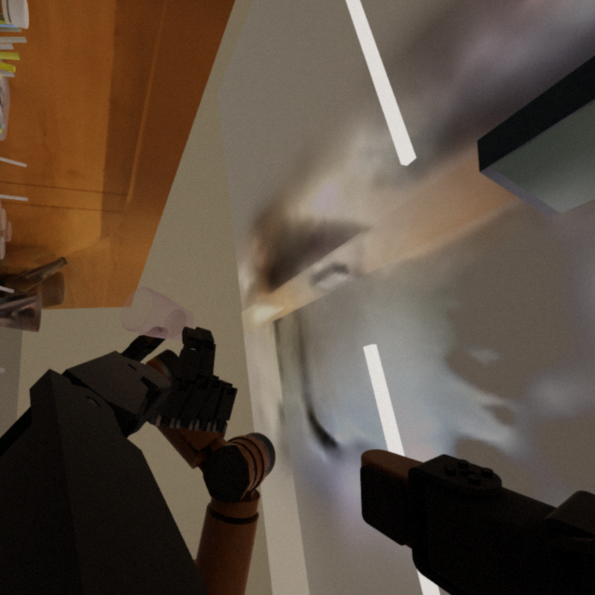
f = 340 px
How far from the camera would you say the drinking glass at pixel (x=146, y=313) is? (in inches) 20.0in
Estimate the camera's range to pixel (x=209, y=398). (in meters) 0.519m
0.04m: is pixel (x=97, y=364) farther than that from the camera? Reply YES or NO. YES
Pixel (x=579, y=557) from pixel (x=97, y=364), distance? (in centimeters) 13.8cm
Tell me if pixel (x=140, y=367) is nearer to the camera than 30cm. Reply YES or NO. YES
